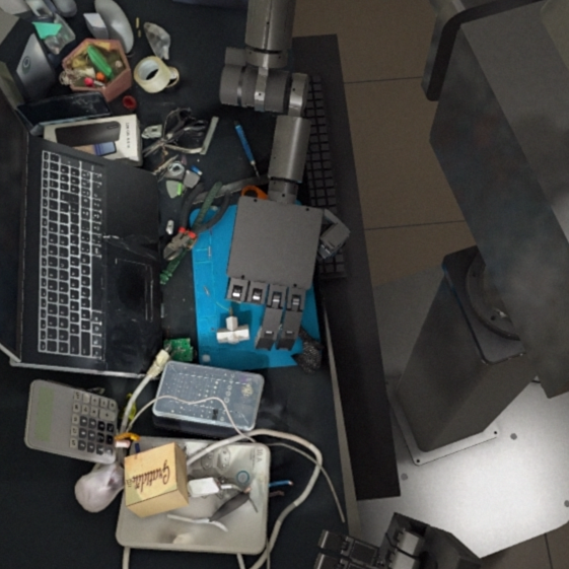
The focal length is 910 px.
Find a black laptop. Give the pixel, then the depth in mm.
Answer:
(36,250), 1389 mm

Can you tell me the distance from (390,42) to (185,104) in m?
1.105

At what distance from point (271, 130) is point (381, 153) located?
0.869 meters

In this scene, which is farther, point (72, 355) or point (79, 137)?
point (79, 137)

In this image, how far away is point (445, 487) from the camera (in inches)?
67.50

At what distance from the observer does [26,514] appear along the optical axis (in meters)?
1.397

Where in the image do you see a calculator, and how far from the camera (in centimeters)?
(74, 411), 135.4 centimeters

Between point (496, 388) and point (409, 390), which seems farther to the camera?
point (409, 390)

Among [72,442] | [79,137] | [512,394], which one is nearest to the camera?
[72,442]

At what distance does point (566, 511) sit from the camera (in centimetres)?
169.6

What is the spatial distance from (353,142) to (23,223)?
49.68 inches

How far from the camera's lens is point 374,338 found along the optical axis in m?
1.599

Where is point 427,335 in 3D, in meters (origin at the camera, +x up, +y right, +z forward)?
(-0.077, 0.217, 1.375)

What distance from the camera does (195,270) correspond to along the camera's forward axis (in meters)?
1.529

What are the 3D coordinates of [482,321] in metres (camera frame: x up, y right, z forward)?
(-0.045, 0.245, 1.118)

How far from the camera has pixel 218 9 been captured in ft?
5.648

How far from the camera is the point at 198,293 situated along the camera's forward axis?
4.976 ft

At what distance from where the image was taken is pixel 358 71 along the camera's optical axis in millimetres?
2537

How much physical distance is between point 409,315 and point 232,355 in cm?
49.3

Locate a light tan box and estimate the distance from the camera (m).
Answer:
(151,485), 1.305 m
